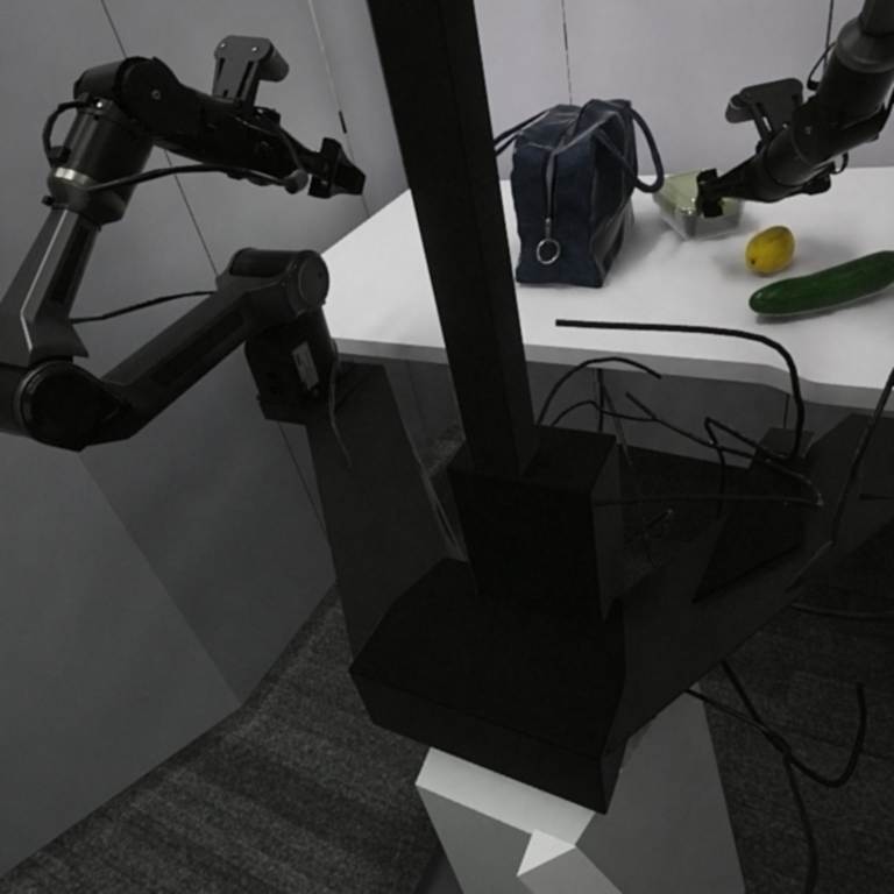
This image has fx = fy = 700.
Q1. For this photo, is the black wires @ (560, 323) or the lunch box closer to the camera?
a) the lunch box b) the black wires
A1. b

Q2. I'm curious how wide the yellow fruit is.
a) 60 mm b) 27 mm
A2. a

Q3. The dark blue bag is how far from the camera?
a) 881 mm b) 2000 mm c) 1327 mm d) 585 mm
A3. a

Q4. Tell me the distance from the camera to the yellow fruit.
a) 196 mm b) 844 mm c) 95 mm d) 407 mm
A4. b

